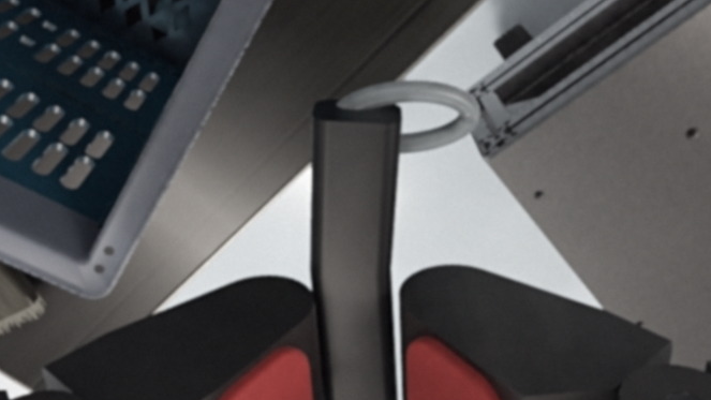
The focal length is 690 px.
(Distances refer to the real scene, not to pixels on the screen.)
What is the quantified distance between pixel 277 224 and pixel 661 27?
69.4 centimetres

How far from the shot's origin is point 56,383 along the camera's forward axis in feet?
0.450

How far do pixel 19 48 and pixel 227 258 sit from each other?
929 millimetres

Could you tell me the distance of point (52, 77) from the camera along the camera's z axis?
24.9 cm

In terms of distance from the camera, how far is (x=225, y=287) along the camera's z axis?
0.163 m

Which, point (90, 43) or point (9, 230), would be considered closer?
point (9, 230)

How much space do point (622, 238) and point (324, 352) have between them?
57.8 centimetres

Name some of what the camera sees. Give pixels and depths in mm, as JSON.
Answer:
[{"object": "black bar", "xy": [341, 200], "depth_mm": 147}]

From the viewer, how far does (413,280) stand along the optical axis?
0.530 ft

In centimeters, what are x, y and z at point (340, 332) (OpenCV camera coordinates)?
(-0.3, 3.1, 16.2)

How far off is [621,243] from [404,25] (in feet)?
1.491

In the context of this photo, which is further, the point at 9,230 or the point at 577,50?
the point at 577,50

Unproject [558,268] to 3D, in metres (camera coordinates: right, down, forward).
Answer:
(0.349, 0.118, 1.188)

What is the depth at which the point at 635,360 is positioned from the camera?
132 millimetres

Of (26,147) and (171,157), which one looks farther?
(26,147)

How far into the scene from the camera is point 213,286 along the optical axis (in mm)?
1189

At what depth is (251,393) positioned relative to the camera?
136mm

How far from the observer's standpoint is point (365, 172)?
0.144m
